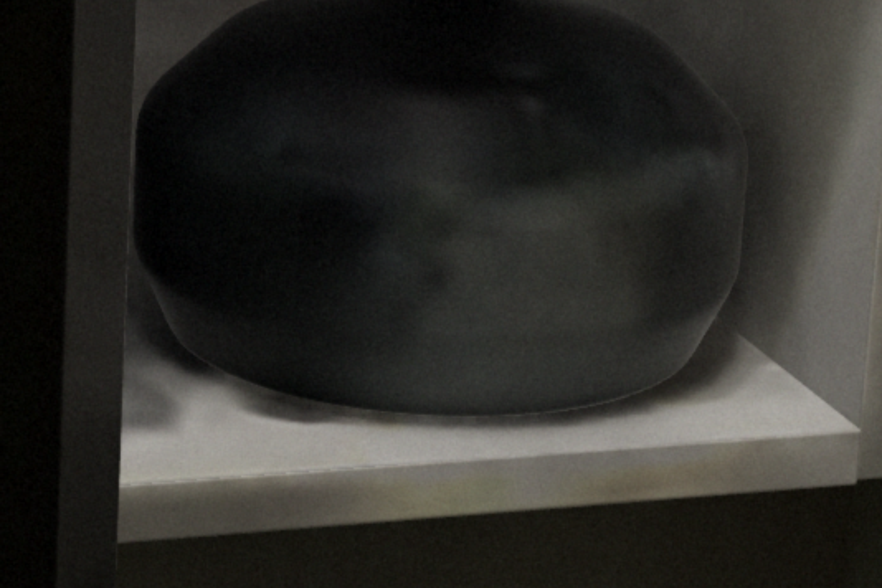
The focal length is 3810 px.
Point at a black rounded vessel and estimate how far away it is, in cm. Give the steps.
Location: (441, 101)
Endpoints: (135, 158), (746, 182)
Span in pixels = √((746 - 135)² + (182 - 158)²) = 611 px
Physical span ≈ 19.8 cm
Distance = focal length · physical span / span in pixels = 3810 · 19.8 / 611 = 123.5 cm
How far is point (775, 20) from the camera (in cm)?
127.6
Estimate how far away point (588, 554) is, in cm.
132.0
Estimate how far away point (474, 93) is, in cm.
119.7
